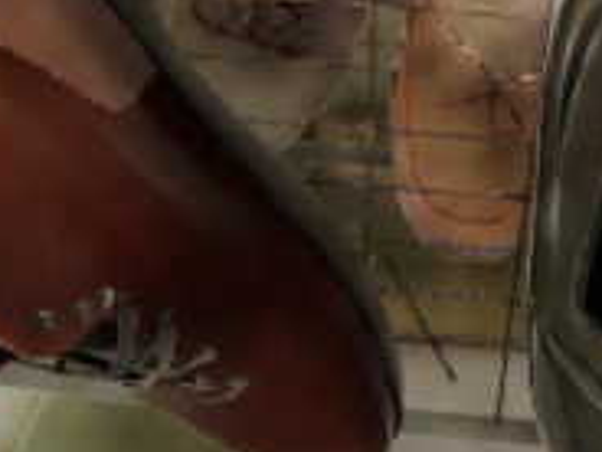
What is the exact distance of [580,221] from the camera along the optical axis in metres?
0.403

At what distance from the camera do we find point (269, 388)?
487 mm

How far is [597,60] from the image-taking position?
369 millimetres

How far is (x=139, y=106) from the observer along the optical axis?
44.3 centimetres

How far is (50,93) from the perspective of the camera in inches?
15.79

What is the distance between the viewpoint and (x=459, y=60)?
0.611 m

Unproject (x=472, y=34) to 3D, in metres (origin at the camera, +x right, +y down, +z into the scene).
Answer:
(0.092, -0.102, 0.658)

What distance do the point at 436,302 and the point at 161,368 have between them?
53.5 centimetres

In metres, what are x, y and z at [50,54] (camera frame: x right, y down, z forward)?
(-0.079, -0.055, 0.407)

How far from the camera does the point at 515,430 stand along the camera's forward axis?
583 mm

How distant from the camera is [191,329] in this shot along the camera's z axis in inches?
17.48
